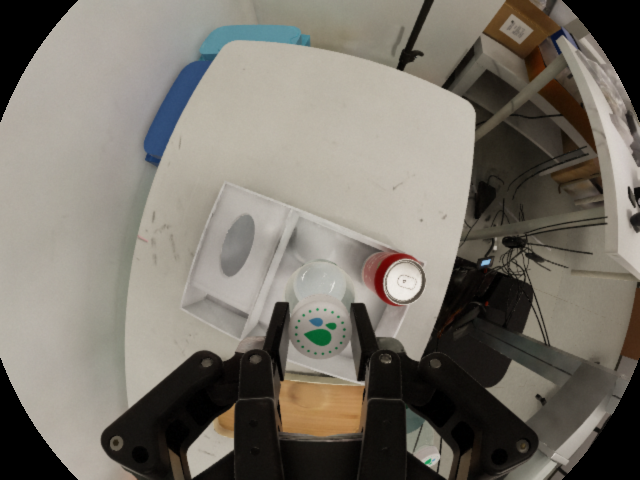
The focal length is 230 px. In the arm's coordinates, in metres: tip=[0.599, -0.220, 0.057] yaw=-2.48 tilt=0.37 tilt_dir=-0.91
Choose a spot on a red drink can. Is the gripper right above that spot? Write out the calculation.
Red drink can: pixel (404, 278)
Going straight down, the gripper lands at: (320, 312)
Offset right in the image: about 0.098 m
Offset up in the image: about 0.002 m
Image right, in the arm's axes = (cos(yaw), sin(yaw)) = (cos(-2.48), sin(-2.48)) = (-0.789, -0.614)
Image up, in the arm's axes = (-sin(yaw), cos(yaw)) = (0.614, -0.789)
Move = offset right * image right + offset up * image up = 0.098 * (-0.789, -0.614) + 0.002 * (0.614, -0.789) = (-0.076, -0.062) m
Target = tip + move = (0.599, -0.220) + (-0.076, -0.062) = (0.523, -0.282) m
Length of the move = sqrt((-0.076)^2 + (-0.062)^2) = 0.098 m
Lined up (within 0.02 m)? 0.098 >= 0.02, so no
